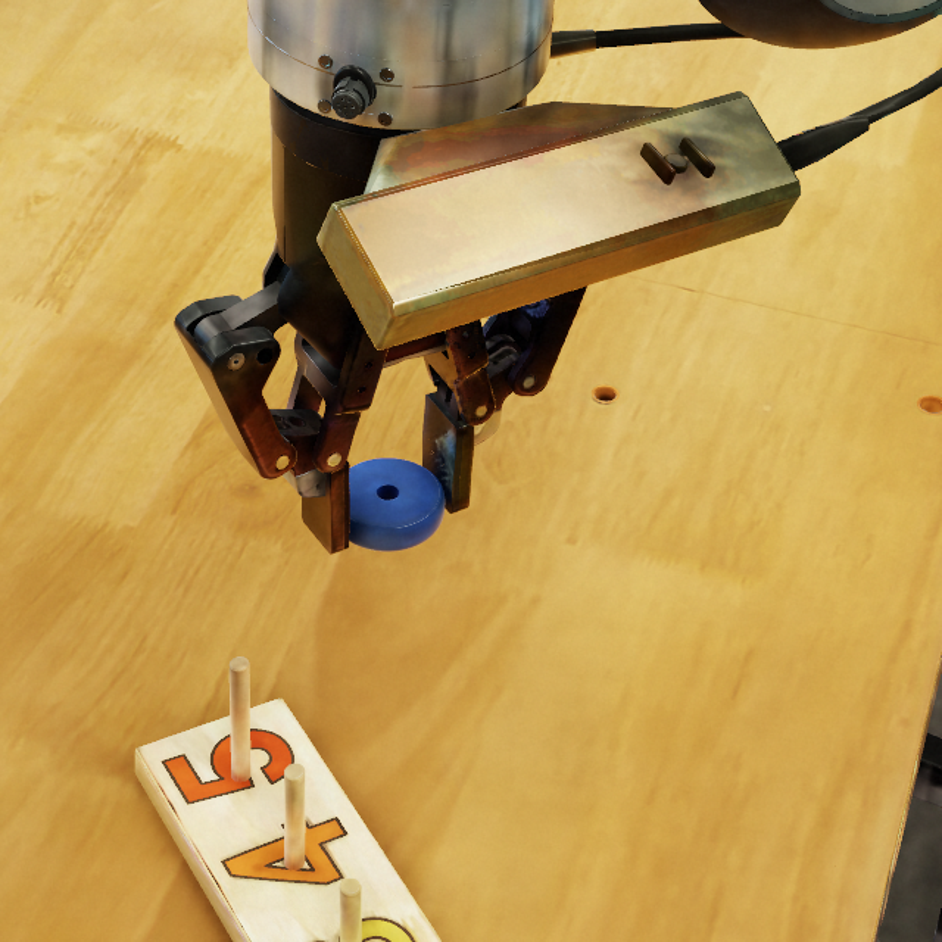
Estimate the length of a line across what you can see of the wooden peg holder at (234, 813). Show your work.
Real size ≈ 5.7 cm
Edge pixels: (201, 888), (345, 794)
Apparent size = √((345 − 201)² + (888 − 794)²) = 172 px
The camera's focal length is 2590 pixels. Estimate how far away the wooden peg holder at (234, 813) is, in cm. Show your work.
Depth = focal length × real size / apparent size = 2590 × 5.7 / 172 = 85.8 cm
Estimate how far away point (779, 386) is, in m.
1.041
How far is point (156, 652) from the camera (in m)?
0.912
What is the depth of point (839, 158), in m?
1.165
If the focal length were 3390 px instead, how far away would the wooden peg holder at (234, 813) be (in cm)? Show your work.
Depth = focal length × real size / apparent size = 3390 × 5.7 / 172 = 112.3 cm
